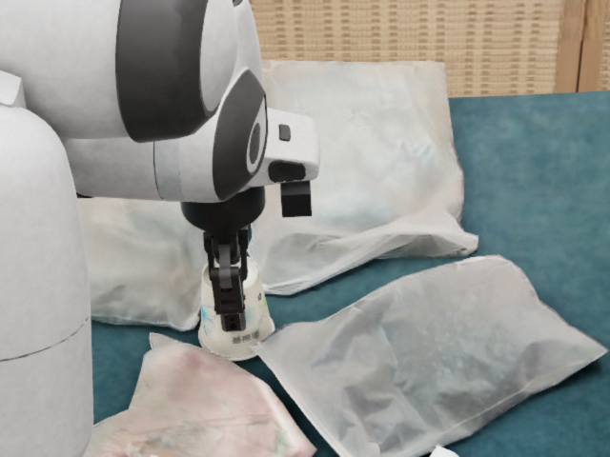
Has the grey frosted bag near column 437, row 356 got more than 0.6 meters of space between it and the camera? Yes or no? Yes
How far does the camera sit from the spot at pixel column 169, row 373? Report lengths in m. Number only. 1.37
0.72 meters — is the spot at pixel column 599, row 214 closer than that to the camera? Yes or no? No
